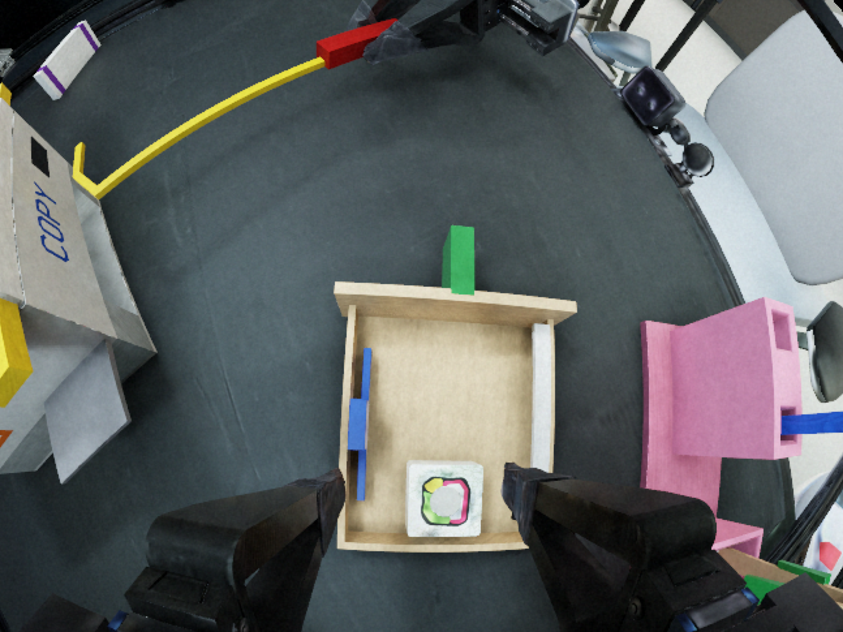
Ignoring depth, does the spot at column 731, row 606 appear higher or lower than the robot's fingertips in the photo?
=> Lower
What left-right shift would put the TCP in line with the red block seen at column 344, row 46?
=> Left 4.3 centimetres
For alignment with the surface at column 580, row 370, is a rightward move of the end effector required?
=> Yes
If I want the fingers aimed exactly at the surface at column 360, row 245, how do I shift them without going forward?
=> Left 3.5 centimetres / up 8.5 centimetres
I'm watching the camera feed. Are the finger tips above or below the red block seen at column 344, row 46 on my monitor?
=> Below
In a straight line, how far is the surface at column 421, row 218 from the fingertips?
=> 16.4 centimetres
